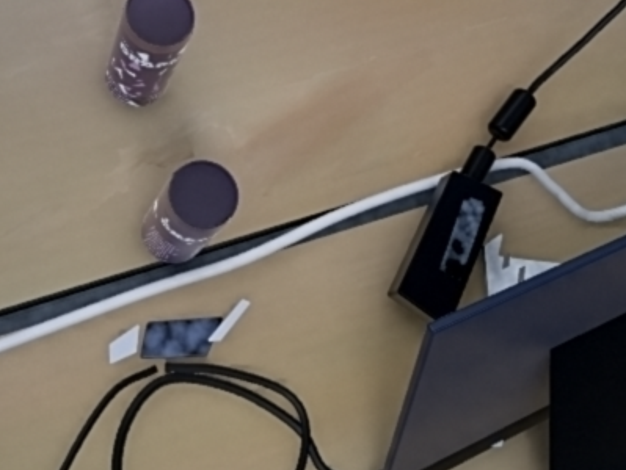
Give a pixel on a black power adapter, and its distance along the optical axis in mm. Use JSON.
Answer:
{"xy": [441, 242], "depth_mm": 822}

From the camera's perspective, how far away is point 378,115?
864mm

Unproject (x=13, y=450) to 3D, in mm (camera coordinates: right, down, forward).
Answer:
(-211, 152, 732)

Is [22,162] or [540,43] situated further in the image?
[540,43]

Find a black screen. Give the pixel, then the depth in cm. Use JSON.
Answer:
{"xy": [565, 364], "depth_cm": 74.3}

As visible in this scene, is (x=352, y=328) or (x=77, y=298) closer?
(x=77, y=298)

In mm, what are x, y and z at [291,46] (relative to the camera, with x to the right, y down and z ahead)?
(-18, -158, 853)

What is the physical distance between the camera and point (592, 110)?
927 millimetres

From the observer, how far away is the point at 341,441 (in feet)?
2.628

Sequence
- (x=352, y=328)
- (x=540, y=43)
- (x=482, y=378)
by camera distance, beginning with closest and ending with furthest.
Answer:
(x=482, y=378), (x=352, y=328), (x=540, y=43)

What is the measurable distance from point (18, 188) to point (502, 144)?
409mm

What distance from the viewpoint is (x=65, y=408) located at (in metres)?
0.747

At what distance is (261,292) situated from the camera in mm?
805

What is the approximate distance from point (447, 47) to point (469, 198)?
0.491 ft

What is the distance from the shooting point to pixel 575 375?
75.4 centimetres

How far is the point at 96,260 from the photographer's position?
2.538ft

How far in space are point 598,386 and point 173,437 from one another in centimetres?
32.1

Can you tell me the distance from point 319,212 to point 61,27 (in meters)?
0.249

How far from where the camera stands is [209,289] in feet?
2.605
